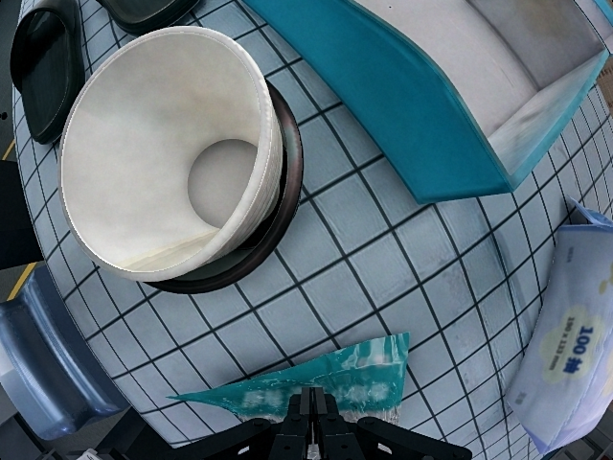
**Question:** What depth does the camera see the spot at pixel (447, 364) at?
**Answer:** 18 centimeters

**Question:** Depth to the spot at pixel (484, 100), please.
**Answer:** 16 centimeters

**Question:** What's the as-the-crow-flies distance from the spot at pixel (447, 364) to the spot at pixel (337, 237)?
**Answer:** 15 centimeters

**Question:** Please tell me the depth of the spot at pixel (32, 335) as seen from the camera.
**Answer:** 21 centimeters

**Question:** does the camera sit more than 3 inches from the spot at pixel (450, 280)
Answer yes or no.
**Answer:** Yes

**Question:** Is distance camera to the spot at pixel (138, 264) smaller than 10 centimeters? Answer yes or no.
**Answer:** Yes

